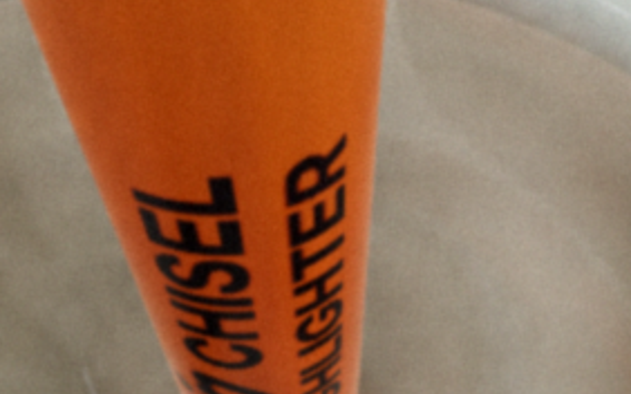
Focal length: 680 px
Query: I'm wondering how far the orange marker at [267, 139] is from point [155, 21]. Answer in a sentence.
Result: The real-world distance between point [155, 21] and the orange marker at [267, 139] is approximately 0.8 cm.
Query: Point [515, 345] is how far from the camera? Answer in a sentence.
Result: The depth of point [515, 345] is 10.8 cm.
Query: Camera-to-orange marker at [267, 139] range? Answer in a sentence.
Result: The camera sees the orange marker at [267, 139] at a depth of 3.3 cm.
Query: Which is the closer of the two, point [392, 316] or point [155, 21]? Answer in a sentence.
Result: Between point [155, 21] and point [392, 316], the nearer to the camera turns out to be point [155, 21].
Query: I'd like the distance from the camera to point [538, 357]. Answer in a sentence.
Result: Point [538, 357] is at a depth of 10.6 cm.
